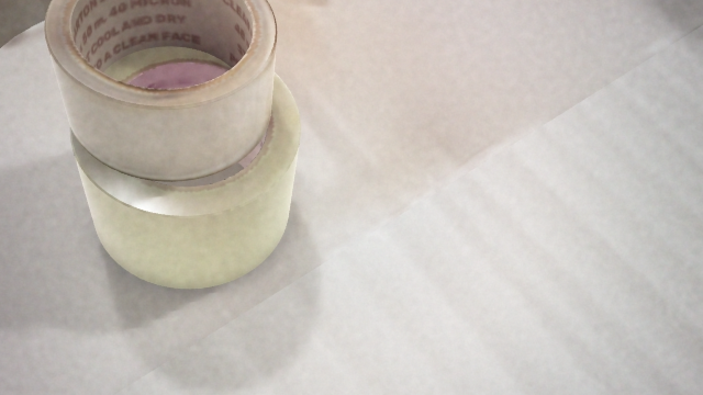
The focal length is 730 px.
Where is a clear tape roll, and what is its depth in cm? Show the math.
Pixel: (234, 117)
Edge pixels: (60, 91), (272, 91)
Size in pixels = 272 - 60 = 212 px
Real size ≈ 8.5 cm
Depth = focal length * real size / size in pixels = 730 * 8.5 / 212 = 29.3 cm
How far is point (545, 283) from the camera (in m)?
0.40
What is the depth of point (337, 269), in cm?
38.8
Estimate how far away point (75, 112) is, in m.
0.30
